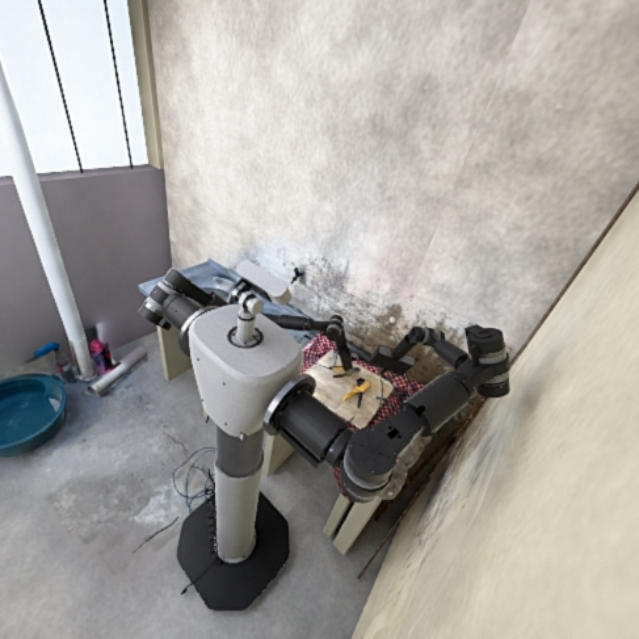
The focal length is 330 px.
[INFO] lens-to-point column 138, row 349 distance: 2.39 m
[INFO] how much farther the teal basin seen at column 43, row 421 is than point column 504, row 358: 1.10 m
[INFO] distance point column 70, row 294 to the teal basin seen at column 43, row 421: 0.85 m
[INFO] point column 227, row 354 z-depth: 0.76 m
